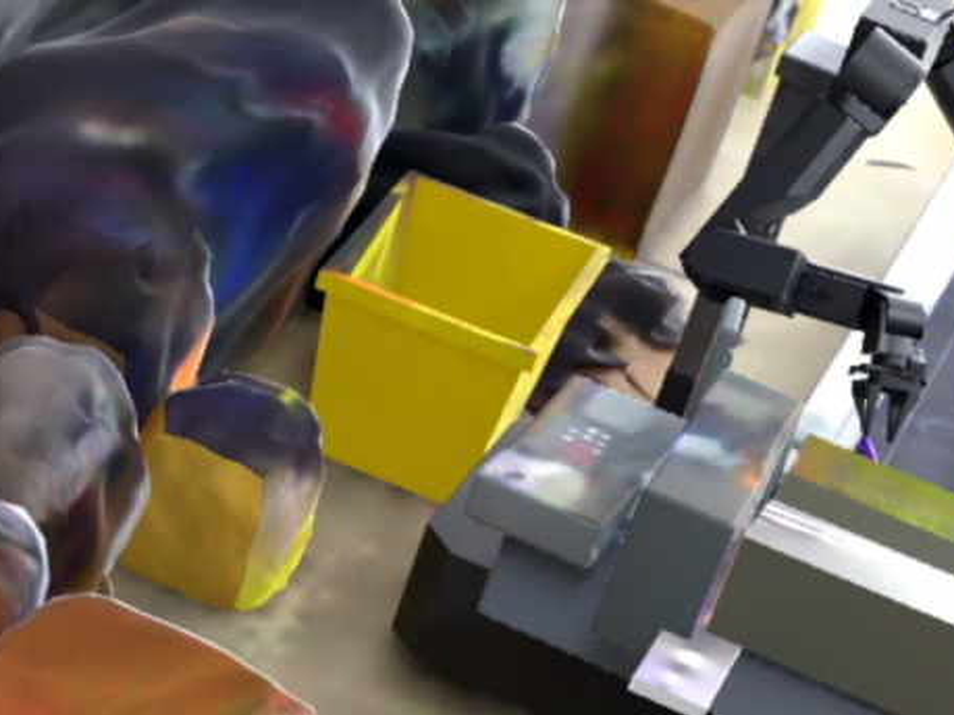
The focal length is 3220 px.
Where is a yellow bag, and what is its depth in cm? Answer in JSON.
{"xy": [233, 439], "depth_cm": 524.4}
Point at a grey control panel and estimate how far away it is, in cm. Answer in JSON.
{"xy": [580, 477], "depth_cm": 429.0}
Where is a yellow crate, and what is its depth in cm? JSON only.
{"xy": [483, 279], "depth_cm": 623.3}
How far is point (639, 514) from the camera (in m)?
4.01
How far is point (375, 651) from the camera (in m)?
5.36
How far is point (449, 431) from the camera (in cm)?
580.6
